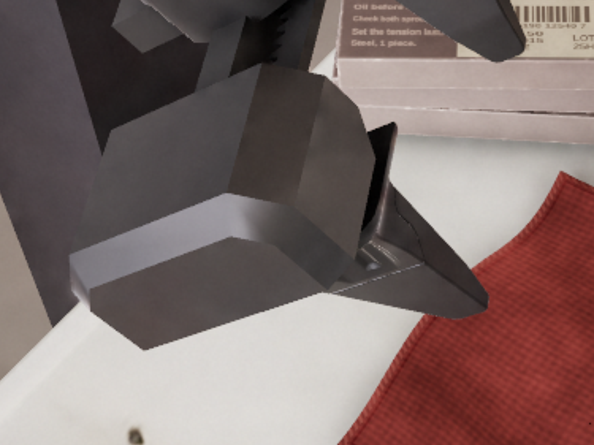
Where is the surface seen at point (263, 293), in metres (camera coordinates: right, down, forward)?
(-0.006, 0.014, 0.322)

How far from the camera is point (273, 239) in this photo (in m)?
0.31

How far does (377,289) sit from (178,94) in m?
0.72

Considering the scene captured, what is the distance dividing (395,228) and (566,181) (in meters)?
0.15

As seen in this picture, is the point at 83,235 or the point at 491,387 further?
the point at 491,387

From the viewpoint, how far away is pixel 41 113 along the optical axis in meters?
1.07

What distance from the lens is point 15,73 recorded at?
3.456 feet

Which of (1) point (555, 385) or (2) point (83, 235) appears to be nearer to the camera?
(2) point (83, 235)

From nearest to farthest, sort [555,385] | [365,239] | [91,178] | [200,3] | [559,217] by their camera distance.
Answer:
[365,239] < [200,3] < [555,385] < [559,217] < [91,178]

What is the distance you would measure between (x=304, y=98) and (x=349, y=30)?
0.578 feet

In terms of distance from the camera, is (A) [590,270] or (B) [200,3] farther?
(A) [590,270]

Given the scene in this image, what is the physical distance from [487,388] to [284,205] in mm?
171

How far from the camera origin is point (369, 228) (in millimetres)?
329

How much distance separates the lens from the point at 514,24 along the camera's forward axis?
442 millimetres

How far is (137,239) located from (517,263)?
187mm

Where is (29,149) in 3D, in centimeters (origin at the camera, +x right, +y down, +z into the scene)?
(-18.1, -4.9, 113.0)

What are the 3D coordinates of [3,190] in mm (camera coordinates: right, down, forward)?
(-214, -23, 1222)

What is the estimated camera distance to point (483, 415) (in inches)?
17.93

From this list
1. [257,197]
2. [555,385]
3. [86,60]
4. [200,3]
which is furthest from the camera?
[86,60]

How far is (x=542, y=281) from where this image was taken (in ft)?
1.57

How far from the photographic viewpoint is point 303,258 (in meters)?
0.31

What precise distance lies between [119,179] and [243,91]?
0.109 feet

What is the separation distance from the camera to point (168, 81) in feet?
3.52
